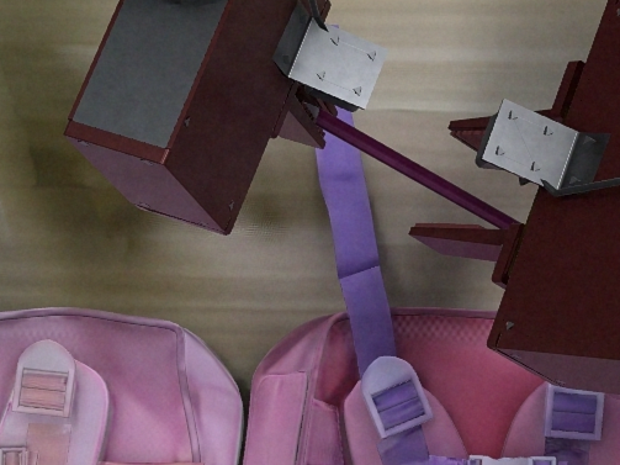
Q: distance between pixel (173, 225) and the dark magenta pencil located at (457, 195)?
~28.4 cm.
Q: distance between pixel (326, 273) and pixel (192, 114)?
~43.3 cm.
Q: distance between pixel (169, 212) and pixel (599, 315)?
~17.5 cm.
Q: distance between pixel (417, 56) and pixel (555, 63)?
~8.2 cm.
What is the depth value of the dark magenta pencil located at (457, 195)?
~92.0 cm.
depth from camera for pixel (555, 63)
~117.6 cm.
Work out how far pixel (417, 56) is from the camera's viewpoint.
~118.2 cm.
